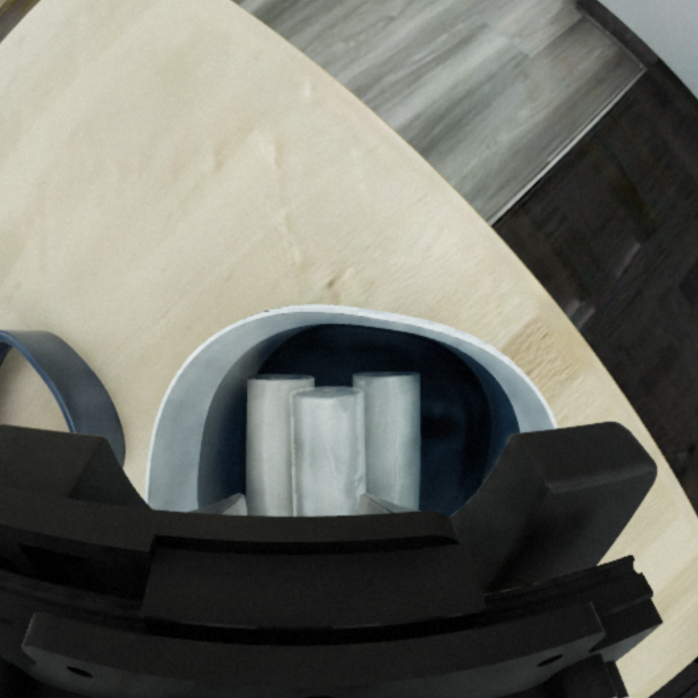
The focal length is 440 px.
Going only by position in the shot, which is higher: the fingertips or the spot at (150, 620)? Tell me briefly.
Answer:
The fingertips are higher in the shot.
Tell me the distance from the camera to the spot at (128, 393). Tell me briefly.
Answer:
24.6 cm.
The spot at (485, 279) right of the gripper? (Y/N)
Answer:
Y
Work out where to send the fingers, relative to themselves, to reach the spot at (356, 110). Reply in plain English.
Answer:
3.3 cm to the right, 13.3 cm up and 15.2 cm forward, gripper frame.
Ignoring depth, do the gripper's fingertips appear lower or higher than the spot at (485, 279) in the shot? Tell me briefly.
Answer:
The gripper's fingertips are lower in the shot.
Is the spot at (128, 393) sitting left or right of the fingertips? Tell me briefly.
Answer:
Hmm, left.
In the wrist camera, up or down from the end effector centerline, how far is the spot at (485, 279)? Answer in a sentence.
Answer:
Go 5.1 cm up.
